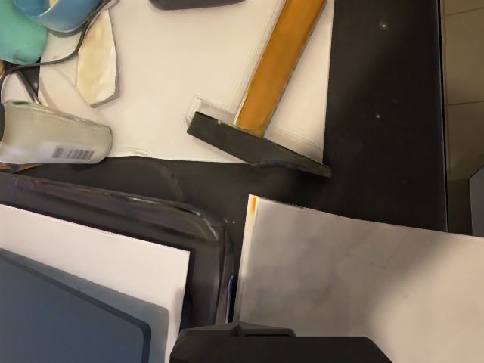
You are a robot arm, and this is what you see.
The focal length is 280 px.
The in-plane displacement between the gripper axis and the bottle at <64, 143> amounts to 12.2 cm left and 12.0 cm up.
For the fingertips to be even with the bottle at <64, 143>, the arm must advance 1.8 cm.
Aligning the TCP with the flat cream-white fragment requires a shift to the left.
I need to move sideways to line up with point <54, 40>, and the move is 17.7 cm left.
To line the gripper up with point <153, 1>, it needs to move 6.5 cm left.
The forward distance from the fingertips along the gripper's axis to point <237, 9> is 0.8 cm.
The planar move that aligns the end effector with point <237, 9> is 0.2 cm left and 21.0 cm up.
